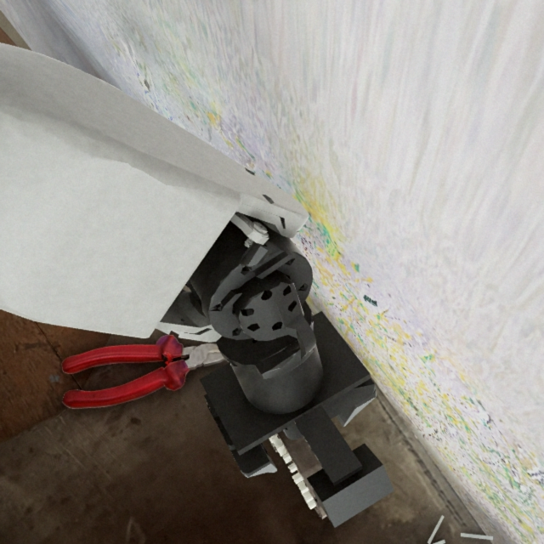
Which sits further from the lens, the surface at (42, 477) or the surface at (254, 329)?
Looks like the surface at (42, 477).
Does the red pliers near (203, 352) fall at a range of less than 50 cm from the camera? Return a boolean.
false
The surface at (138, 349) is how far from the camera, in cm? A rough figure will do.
Approximately 67 cm.
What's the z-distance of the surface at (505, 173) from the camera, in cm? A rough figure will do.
That's 28 cm.
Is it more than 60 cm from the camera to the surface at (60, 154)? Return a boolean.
false
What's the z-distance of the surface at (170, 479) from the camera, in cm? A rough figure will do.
Around 63 cm.
